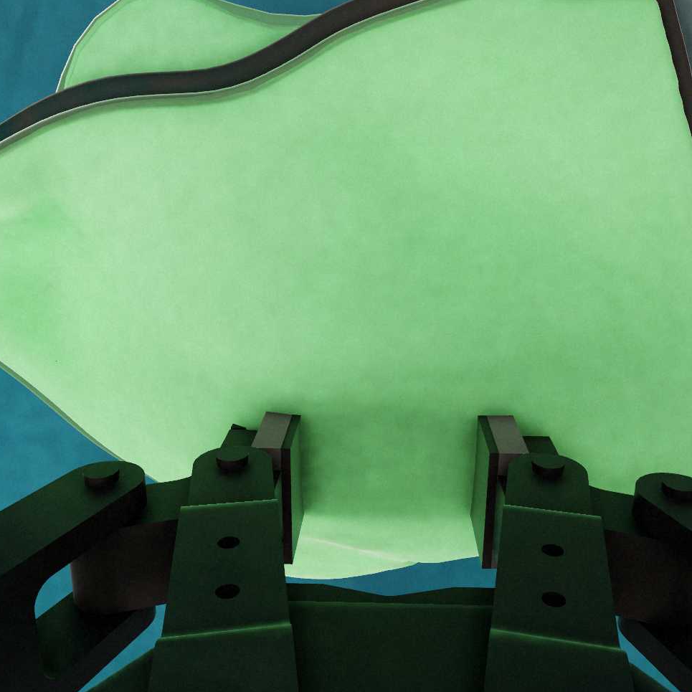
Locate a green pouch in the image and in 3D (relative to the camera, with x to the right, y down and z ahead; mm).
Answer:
[145, 272], at (-41, -15, 153)

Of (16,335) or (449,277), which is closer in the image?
(449,277)

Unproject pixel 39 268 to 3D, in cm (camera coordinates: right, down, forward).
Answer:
(-7.3, -1.8, 17.8)

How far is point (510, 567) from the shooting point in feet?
0.262

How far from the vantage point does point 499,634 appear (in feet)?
0.218

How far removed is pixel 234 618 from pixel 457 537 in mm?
86

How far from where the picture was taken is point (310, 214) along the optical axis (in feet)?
0.479

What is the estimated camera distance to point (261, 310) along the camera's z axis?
0.140m

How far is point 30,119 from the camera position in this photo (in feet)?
0.524

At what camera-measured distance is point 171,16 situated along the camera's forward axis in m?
0.160

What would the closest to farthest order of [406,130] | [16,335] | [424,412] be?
[424,412] < [406,130] < [16,335]

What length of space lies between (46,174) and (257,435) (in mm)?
76

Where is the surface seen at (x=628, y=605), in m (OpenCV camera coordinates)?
(0.042, 0.038, 0.107)

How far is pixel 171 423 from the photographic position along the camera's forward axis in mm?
159

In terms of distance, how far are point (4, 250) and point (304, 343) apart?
0.081 metres

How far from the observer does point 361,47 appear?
153 mm

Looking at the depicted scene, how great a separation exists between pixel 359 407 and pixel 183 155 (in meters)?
0.063

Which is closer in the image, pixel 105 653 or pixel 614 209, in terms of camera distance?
pixel 105 653
